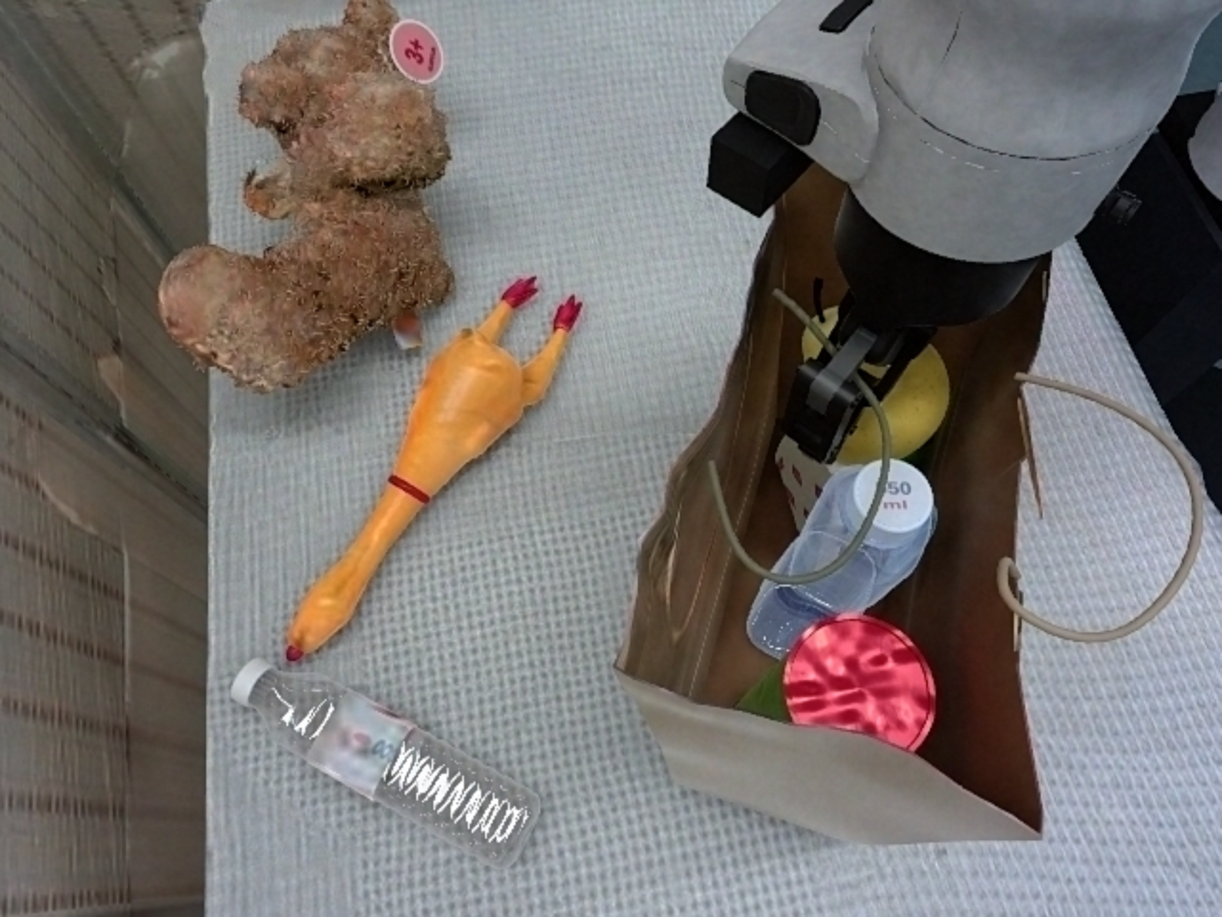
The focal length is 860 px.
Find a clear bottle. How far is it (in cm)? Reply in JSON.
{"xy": [335, 732], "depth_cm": 51.4}
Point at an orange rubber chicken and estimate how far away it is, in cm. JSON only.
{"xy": [485, 392], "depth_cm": 60.7}
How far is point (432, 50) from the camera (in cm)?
69.1
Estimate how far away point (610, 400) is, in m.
0.664
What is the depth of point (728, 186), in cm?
32.0
